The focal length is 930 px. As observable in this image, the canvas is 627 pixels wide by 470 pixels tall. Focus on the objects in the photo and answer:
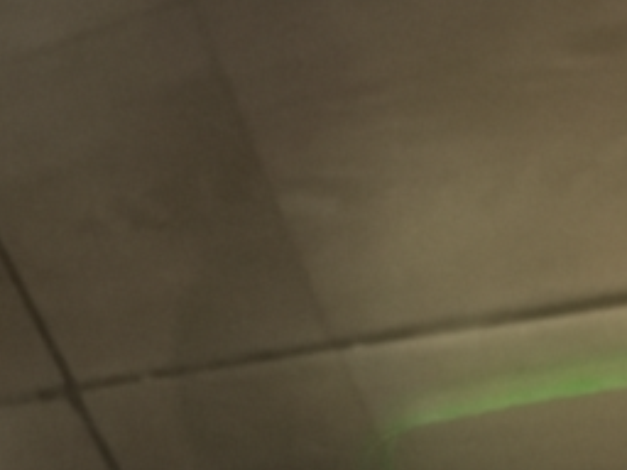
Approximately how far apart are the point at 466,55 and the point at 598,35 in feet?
0.13

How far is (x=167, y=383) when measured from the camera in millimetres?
393

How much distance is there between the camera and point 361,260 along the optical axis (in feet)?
1.08

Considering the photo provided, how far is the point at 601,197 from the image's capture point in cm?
27.9

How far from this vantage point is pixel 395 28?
0.29 meters

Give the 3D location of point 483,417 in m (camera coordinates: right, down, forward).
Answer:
(0.062, 0.067, 0.330)

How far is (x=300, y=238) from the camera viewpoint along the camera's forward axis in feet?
1.10

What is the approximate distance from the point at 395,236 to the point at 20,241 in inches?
6.48

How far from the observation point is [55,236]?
1.273 ft

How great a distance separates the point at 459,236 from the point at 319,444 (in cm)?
11.4

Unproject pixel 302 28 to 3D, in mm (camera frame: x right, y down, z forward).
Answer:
(-2, -66, 305)

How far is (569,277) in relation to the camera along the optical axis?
0.966ft

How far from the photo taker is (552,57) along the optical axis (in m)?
0.27

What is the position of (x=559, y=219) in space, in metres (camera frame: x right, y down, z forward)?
(0.079, -0.005, 0.288)

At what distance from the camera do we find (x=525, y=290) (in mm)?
303
